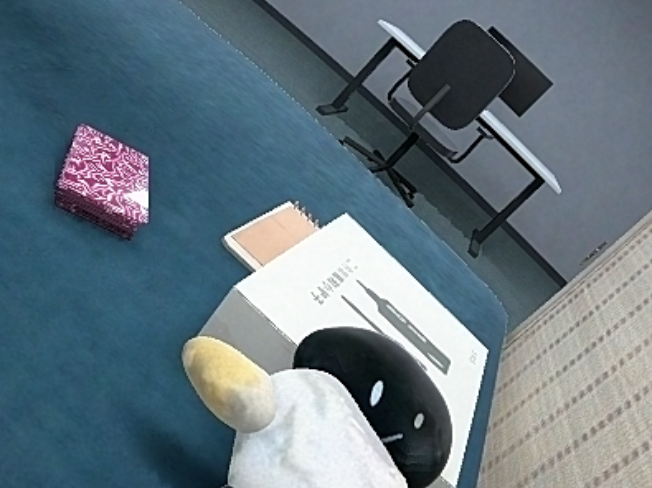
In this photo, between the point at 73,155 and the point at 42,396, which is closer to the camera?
the point at 42,396

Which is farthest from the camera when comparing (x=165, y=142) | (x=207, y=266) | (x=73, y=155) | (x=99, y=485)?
(x=165, y=142)

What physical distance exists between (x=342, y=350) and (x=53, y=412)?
0.135m

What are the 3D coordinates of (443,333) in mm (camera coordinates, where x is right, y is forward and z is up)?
(85, 463, -65)

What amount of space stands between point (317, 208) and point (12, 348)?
0.425m

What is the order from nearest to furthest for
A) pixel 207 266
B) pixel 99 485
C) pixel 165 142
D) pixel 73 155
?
pixel 99 485
pixel 73 155
pixel 207 266
pixel 165 142

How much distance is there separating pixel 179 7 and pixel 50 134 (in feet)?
1.810

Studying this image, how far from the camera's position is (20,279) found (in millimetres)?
310

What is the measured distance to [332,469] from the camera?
0.253 meters

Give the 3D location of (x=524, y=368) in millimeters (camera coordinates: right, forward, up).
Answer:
(233, 726, -145)

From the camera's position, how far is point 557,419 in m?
0.588

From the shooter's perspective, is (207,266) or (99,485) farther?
(207,266)

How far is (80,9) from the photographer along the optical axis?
64.4cm

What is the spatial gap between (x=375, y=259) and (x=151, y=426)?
0.232 meters

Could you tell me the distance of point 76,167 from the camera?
0.389 metres

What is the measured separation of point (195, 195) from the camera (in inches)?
20.01

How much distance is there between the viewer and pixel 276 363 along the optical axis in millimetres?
334

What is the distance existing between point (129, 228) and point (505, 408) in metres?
0.485

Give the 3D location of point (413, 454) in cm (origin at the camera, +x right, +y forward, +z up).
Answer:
(3.8, 27.3, -9.3)

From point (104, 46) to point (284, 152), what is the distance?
23.4cm

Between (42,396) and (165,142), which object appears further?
(165,142)

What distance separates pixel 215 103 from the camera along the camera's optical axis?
70.0cm

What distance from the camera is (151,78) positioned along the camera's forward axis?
24.78 inches
